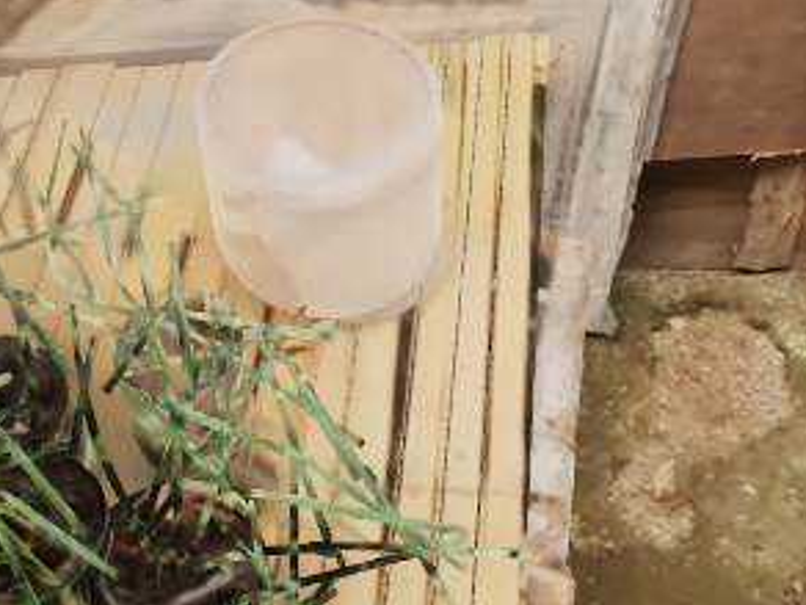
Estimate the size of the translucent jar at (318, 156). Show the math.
True size ≈ 18.4 cm
Opposite edges: (318, 13), (318, 317)
Apparent size = 317 - 13 = 304 px
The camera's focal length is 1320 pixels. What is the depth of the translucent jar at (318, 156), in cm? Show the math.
Depth = focal length × true size / apparent size = 1320 × 18.4 / 304 = 79.9 cm
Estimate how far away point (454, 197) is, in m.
0.86
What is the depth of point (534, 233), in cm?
84.4
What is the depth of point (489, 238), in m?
0.84
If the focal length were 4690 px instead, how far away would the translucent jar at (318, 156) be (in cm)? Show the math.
Depth = focal length × true size / apparent size = 4690 × 18.4 / 304 = 283.9 cm
